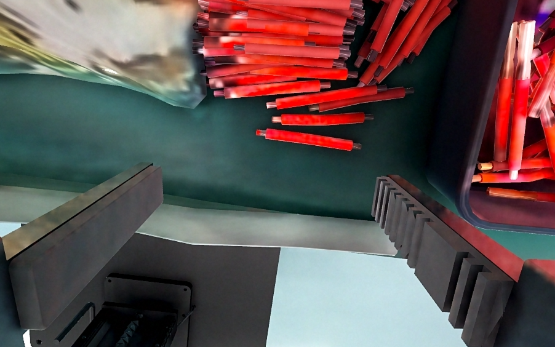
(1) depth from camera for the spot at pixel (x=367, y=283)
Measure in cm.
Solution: 102.6 centimeters
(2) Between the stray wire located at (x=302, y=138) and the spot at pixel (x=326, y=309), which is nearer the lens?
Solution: the stray wire located at (x=302, y=138)
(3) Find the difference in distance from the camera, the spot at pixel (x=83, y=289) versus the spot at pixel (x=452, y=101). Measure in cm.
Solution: 50.4 centimeters
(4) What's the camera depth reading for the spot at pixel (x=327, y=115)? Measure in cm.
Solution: 16.0 centimeters
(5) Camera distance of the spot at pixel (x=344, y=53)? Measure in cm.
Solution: 13.8 centimeters
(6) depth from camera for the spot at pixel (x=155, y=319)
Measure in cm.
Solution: 60.5 centimeters
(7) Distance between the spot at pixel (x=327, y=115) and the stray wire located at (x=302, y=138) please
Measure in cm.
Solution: 1.7 centimeters
